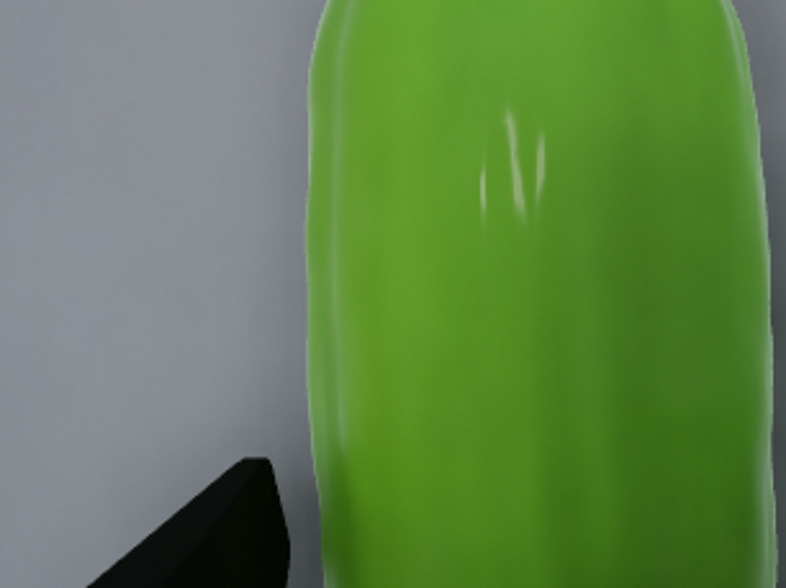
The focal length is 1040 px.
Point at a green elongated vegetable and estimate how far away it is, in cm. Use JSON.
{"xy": [592, 96], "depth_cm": 8.8}
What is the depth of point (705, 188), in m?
0.094
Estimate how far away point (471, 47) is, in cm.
8.8
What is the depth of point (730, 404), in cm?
9.6
